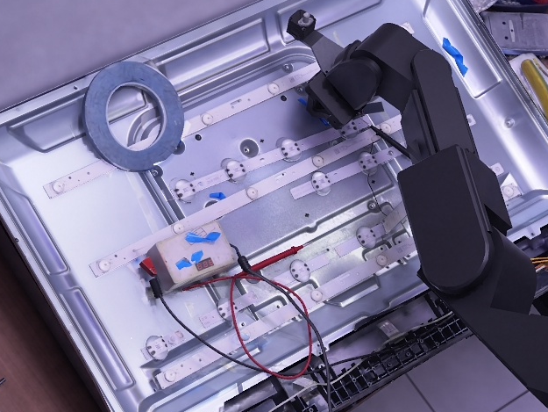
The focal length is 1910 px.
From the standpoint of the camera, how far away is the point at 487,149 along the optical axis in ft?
8.123

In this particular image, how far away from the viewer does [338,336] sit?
7.419 feet

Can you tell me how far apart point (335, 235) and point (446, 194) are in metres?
0.299

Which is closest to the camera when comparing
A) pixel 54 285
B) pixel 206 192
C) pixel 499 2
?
pixel 54 285

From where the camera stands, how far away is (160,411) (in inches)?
85.05

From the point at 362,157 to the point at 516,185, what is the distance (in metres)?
0.220

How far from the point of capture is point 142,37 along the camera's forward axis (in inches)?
89.90

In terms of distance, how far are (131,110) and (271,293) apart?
0.277 m

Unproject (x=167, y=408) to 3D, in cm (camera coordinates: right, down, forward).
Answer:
(-12.0, 22.8, 216.5)

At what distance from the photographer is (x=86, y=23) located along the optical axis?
215.2cm

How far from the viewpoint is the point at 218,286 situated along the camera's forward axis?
7.442 feet

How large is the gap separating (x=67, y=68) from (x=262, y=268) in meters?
0.333

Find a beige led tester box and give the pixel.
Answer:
(170, 248)

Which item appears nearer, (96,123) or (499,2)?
(96,123)

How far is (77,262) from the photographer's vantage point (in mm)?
2206

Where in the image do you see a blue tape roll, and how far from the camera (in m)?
[97,123], 2.253 m

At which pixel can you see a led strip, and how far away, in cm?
(368,162), 239.5 cm

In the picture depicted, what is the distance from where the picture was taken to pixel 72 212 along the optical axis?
2.227 meters

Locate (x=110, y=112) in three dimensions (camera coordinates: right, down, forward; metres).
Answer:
(-0.195, -0.112, 2.289)

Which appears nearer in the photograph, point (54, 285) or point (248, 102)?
point (54, 285)
